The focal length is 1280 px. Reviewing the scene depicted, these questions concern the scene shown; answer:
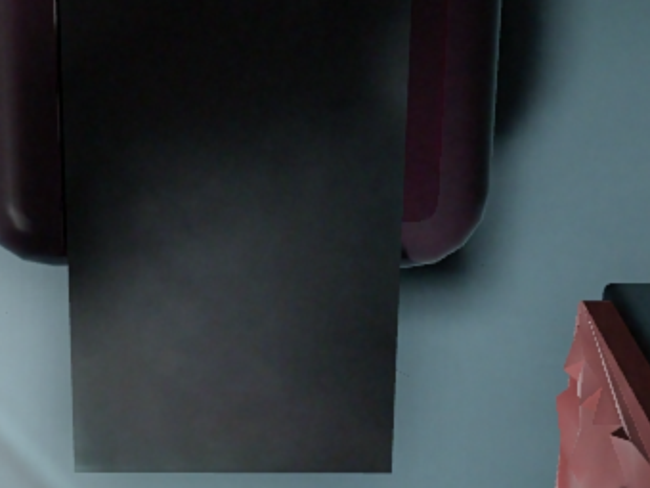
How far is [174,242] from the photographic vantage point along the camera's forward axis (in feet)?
0.356

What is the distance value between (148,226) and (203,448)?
0.021m

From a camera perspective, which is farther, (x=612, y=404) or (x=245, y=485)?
(x=245, y=485)

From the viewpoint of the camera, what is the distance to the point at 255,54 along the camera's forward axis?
0.105 meters

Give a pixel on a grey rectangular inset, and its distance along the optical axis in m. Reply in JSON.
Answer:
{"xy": [255, 155], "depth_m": 0.107}

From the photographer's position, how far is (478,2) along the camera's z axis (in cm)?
10.7

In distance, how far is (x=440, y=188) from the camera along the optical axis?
110 mm

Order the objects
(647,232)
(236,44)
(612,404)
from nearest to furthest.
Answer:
1. (612,404)
2. (236,44)
3. (647,232)

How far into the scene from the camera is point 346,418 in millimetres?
114

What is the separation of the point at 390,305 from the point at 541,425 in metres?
0.033

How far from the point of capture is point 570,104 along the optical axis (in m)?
0.128

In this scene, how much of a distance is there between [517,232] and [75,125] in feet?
0.157

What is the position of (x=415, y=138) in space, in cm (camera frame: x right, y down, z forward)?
(0.8, -0.9, 10.8)

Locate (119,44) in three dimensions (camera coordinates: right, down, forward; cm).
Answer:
(-1.7, -1.6, 10.4)

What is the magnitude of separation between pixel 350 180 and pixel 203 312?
0.056 feet

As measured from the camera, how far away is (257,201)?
0.108 metres

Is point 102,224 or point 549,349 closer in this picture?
point 102,224

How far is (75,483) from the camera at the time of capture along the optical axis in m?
0.134
